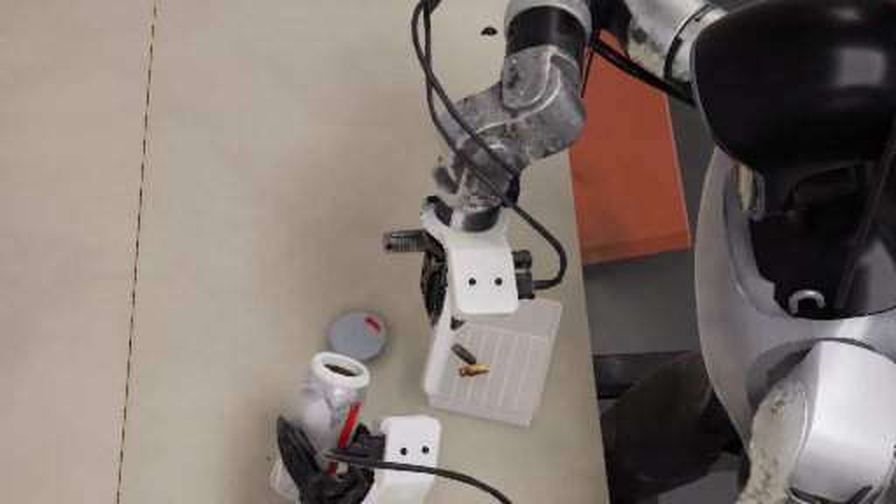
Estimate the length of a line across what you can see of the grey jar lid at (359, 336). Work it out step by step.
Physical size ≈ 5.1 cm
Edges: (332, 325), (386, 347)
Apparent size = √((386 - 332)² + (347 - 325)²) = 58 px
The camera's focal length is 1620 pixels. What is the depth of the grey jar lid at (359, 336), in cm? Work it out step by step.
Distance from the camera = focal length × physical size / apparent size = 1620 × 5.1 / 58 = 142.4 cm
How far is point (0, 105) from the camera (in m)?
1.563
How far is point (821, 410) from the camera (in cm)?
100.8
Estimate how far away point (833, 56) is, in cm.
91.7
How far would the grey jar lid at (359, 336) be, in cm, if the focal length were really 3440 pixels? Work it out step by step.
Distance from the camera = focal length × physical size / apparent size = 3440 × 5.1 / 58 = 302.5 cm
